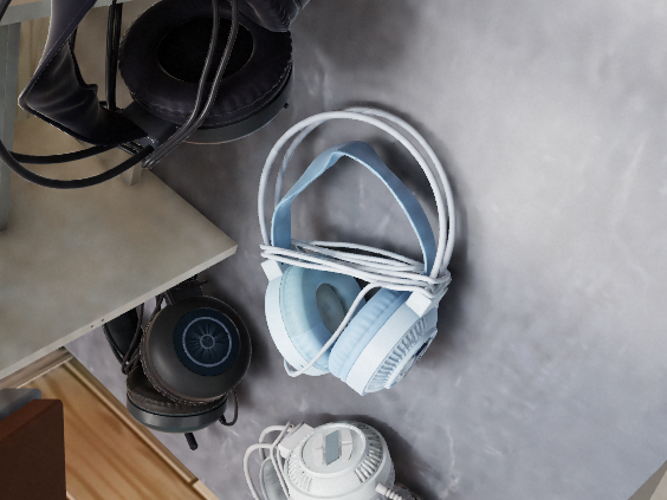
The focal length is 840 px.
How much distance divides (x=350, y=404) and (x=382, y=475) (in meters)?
0.090

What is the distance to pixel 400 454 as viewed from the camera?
811 mm

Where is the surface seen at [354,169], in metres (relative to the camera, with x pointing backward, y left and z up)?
(-0.709, -0.018, 0.068)

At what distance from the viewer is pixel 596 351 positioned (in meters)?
0.626

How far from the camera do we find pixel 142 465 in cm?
113.3

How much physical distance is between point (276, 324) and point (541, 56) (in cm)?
29.7

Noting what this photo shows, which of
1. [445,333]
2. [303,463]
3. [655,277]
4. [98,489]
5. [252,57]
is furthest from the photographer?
[98,489]

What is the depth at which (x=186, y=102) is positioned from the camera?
0.500 meters

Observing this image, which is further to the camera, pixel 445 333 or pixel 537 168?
pixel 445 333

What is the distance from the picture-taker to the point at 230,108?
1.645 ft

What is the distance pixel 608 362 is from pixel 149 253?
0.425 m

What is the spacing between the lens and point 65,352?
1.207m

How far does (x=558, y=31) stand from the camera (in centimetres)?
55.0

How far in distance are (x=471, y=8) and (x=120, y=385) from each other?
28.62 inches

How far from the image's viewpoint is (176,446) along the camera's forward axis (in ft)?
3.518

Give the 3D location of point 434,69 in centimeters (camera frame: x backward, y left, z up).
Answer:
(-62.2, -7.5, 13.5)
